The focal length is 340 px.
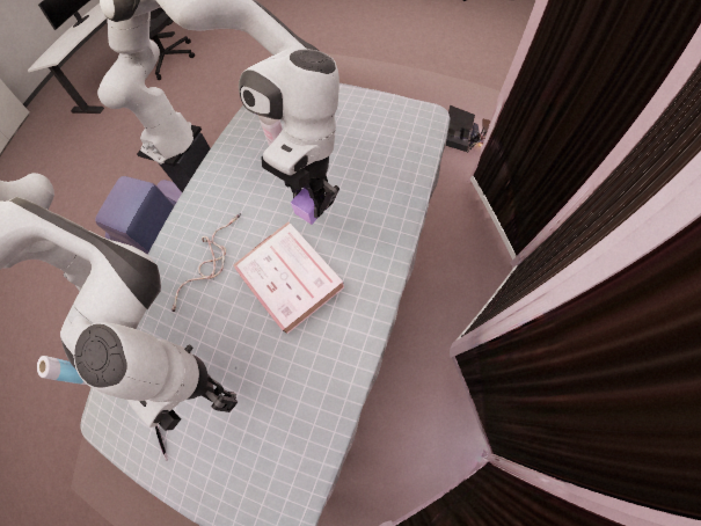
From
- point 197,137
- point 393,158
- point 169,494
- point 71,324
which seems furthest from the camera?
point 197,137

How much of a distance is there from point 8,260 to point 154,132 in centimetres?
73.1

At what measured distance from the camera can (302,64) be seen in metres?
0.416

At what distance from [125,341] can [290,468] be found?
52.0cm

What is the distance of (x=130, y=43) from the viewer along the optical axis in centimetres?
56.2

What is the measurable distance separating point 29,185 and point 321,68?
0.705 metres

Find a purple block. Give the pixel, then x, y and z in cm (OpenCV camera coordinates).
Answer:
(305, 205), at (-9.3, -11.9, 68.3)

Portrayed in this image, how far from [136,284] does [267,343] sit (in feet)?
1.403

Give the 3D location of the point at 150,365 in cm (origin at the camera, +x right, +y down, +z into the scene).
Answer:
(-22.1, 11.4, 31.4)

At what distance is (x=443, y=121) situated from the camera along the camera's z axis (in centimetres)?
97.9

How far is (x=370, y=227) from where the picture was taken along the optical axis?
84.6 centimetres

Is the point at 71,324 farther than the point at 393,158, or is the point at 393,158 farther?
the point at 393,158

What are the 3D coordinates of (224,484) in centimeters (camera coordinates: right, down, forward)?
(-29.0, 51.5, 62.1)

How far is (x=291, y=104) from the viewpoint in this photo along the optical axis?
465 millimetres

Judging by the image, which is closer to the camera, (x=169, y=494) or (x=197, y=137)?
(x=169, y=494)

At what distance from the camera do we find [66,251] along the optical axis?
0.664 m

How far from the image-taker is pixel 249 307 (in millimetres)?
781

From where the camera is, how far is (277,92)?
0.458 m
